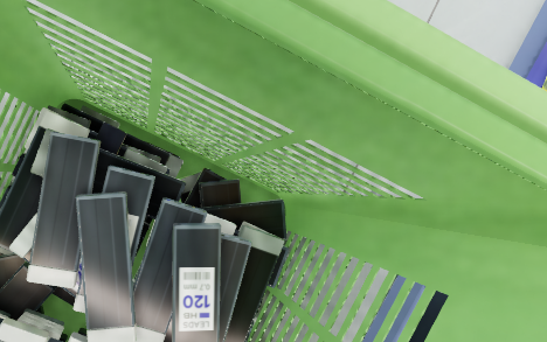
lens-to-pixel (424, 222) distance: 0.195 metres.
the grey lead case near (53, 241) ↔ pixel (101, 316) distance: 0.059 metres.
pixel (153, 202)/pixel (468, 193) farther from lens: Pixel (153, 202).
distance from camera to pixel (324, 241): 0.264 metres.
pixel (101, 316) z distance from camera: 0.203 metres.
